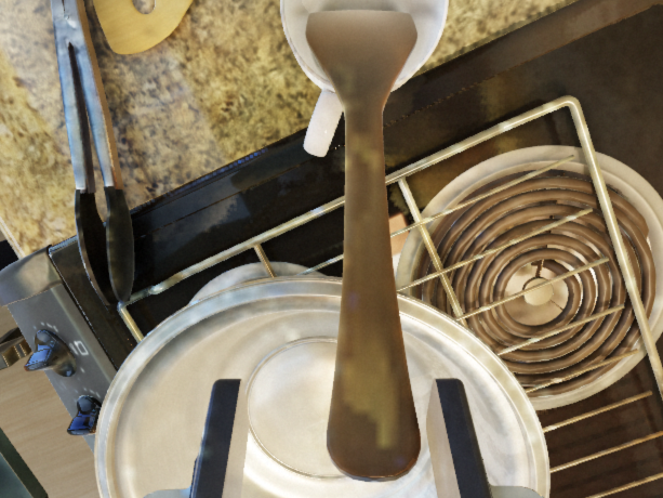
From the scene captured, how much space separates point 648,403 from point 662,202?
18.4 centimetres

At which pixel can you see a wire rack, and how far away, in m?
(458, 148), 0.356 m

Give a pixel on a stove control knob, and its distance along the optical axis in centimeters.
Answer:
(58, 352), 43.5 centimeters

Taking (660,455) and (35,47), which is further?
(660,455)

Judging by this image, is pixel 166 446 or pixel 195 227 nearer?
pixel 166 446

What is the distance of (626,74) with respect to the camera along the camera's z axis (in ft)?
1.183

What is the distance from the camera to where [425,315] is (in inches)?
8.60

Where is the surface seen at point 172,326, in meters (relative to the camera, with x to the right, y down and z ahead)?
(-0.077, 0.038, 0.228)

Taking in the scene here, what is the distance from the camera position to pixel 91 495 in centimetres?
154.4

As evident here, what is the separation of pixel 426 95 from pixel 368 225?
22.6 cm

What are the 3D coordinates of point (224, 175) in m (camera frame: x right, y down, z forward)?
(-0.088, -0.059, 0.389)

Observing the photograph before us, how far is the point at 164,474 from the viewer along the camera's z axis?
285mm

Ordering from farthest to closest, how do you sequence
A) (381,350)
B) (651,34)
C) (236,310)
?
1. (651,34)
2. (236,310)
3. (381,350)

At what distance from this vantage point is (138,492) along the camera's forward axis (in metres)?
0.266

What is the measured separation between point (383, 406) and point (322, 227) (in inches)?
11.15

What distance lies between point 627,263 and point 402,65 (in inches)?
9.44

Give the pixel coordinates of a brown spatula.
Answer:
(378,389)

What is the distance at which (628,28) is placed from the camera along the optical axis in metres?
0.353

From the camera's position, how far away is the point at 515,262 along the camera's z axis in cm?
38.8

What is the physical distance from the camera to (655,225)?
0.385 m
